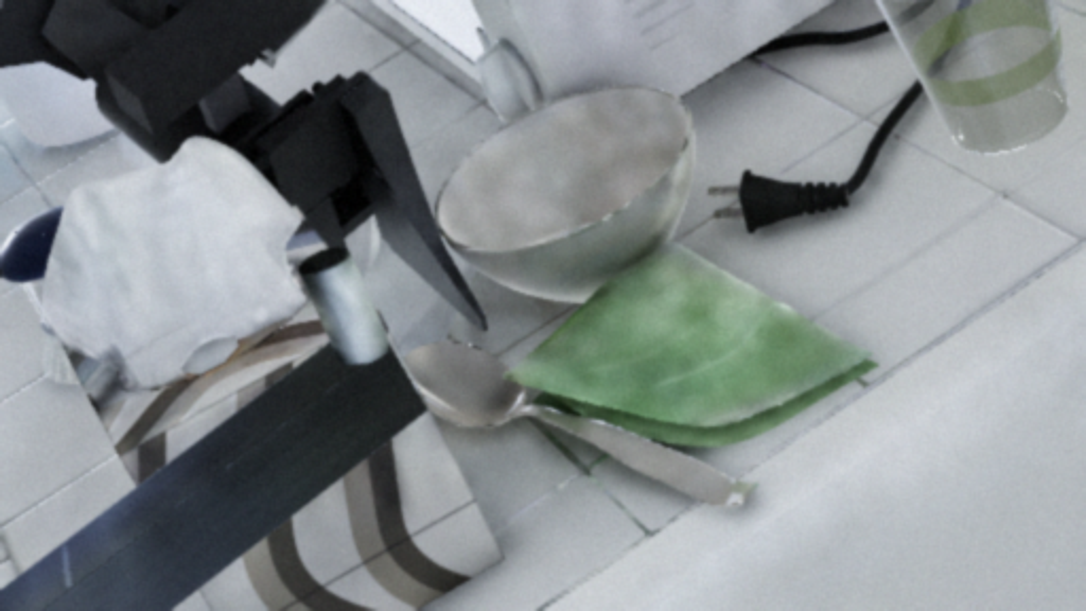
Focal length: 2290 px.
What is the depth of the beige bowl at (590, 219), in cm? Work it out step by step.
Real size ≈ 12.5 cm
Opposite edges: (473, 266), (687, 108)
Size in the image = √((687 - 473)² + (266 - 108)²) = 266 px
Depth = focal length × real size / size in the image = 2290 × 12.5 / 266 = 107.6 cm
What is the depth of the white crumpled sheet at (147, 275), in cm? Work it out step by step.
Real size ≈ 10.4 cm
Opposite edges: (46, 319), (296, 212)
Size in the image = √((296 - 46)² + (319 - 212)²) = 272 px
Depth = focal length × real size / size in the image = 2290 × 10.4 / 272 = 87.6 cm
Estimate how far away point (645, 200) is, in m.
0.995
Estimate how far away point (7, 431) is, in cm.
117.0
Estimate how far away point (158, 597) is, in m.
0.603
